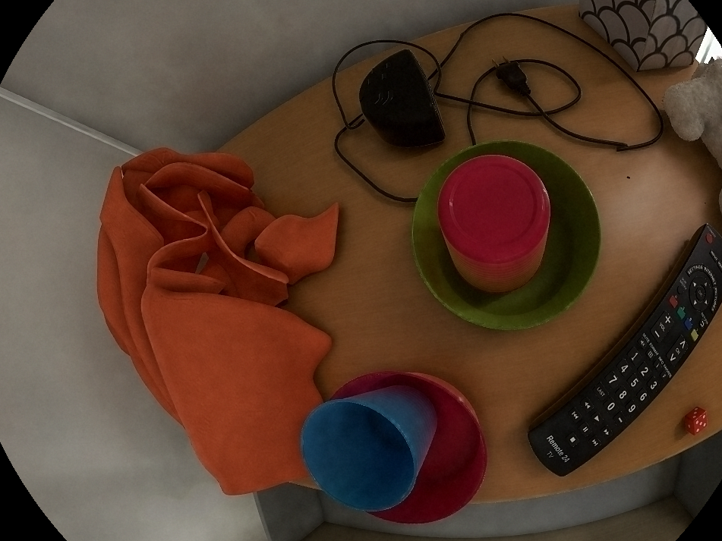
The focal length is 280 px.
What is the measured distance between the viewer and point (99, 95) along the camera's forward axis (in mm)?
254

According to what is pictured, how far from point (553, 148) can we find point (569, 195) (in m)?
0.060

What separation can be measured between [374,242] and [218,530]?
0.667 metres

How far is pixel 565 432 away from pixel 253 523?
70.2 cm

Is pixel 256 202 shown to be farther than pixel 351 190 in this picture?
Yes

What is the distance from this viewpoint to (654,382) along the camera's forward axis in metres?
0.100

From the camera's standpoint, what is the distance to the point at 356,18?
0.867 ft

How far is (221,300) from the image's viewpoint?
218 mm

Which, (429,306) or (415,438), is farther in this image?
(429,306)

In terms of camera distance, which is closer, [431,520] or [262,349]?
[431,520]

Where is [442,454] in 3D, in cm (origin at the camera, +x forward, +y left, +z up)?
(18.2, -6.2, -14.4)

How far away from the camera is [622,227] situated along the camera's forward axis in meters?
0.145

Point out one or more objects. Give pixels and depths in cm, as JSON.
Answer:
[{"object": "blue cup", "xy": [352, 452], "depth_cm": 17.7}, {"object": "orange cloth", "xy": [237, 369], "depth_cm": 19.6}, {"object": "red cup", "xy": [497, 239], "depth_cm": 11.7}, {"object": "black remote control", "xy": [683, 306], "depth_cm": 9.6}, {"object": "black cable", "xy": [507, 73], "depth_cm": 18.5}]

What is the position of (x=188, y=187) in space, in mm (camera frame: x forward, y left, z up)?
(264, 190, 90)

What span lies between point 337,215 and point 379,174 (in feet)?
0.176

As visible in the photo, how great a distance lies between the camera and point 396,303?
0.222 m

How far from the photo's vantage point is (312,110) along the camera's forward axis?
1.019 feet

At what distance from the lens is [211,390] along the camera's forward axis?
0.180 meters
